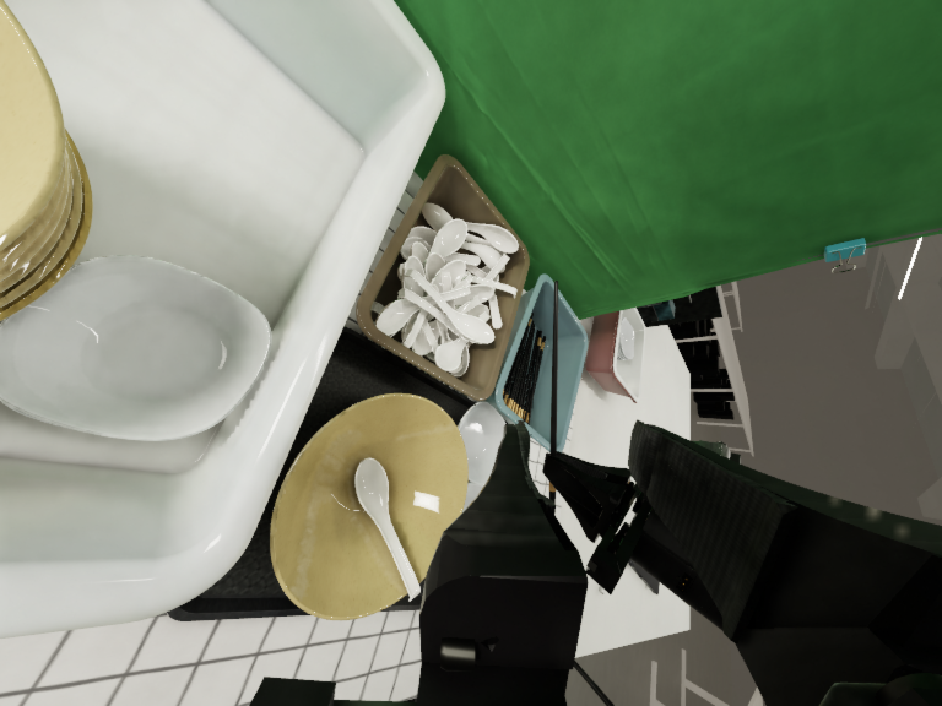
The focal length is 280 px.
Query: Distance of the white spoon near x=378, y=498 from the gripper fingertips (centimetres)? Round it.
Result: 32
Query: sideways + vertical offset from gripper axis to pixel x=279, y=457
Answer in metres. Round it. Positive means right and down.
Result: [-0.17, 0.05]
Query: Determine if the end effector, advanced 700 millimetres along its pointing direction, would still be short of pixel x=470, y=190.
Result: no
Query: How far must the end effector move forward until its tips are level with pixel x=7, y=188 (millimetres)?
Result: 41
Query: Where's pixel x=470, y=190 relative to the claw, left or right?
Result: left
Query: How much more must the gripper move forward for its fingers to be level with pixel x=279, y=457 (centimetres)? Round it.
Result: 5
